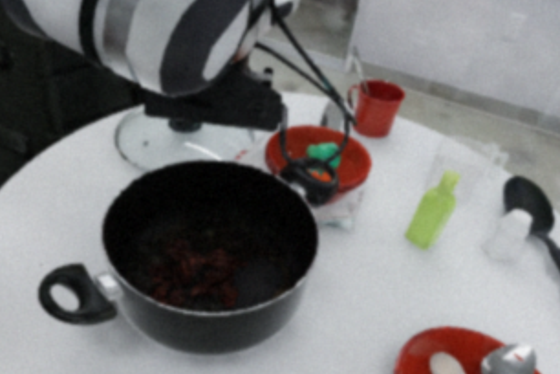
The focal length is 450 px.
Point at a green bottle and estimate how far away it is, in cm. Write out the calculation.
Location: (430, 224)
Edge pixels: (417, 245), (454, 170)
Apparent size = √((454 - 417)² + (245 - 170)²) = 84 px
True size ≈ 12.1 cm
Distance = focal length · true size / apparent size = 450 · 12.1 / 84 = 64.8 cm
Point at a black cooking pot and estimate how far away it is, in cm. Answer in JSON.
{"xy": [222, 336], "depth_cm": 44.9}
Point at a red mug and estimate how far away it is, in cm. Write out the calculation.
Location: (374, 123)
Edge pixels: (360, 134), (381, 80)
Apparent size = √((381 - 360)² + (134 - 80)²) = 58 px
True size ≈ 11.5 cm
Distance = focal length · true size / apparent size = 450 · 11.5 / 58 = 89.2 cm
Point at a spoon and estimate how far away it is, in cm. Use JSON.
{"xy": [518, 373], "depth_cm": 46.3}
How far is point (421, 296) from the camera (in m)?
0.592
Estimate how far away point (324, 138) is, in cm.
75.0
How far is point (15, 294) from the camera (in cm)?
54.7
